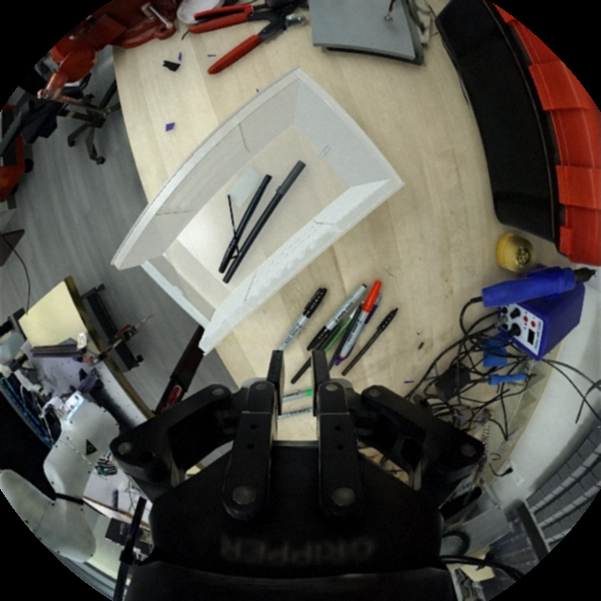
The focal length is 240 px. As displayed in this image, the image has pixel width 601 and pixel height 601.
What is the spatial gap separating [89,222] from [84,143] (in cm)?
54.8

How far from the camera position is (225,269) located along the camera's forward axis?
0.32 m

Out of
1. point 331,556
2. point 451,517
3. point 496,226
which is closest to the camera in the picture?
point 331,556

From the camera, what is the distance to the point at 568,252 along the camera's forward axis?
0.16 m

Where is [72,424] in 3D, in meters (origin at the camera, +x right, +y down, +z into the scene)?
(-0.523, 0.286, 0.333)

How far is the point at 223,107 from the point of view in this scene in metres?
0.24

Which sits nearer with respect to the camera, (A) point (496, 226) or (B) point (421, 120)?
(B) point (421, 120)

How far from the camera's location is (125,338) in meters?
0.47

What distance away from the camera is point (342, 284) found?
350 mm

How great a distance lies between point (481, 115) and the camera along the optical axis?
0.23 metres

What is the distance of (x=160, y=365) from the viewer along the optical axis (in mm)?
1522

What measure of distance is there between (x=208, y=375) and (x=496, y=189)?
1745 mm

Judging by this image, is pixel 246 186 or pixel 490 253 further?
pixel 490 253

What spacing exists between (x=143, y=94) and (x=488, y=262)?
0.63 metres

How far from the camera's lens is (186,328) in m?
1.41

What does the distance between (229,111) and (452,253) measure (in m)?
0.39

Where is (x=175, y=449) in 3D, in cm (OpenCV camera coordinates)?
(-5.3, 6.2, 8.0)
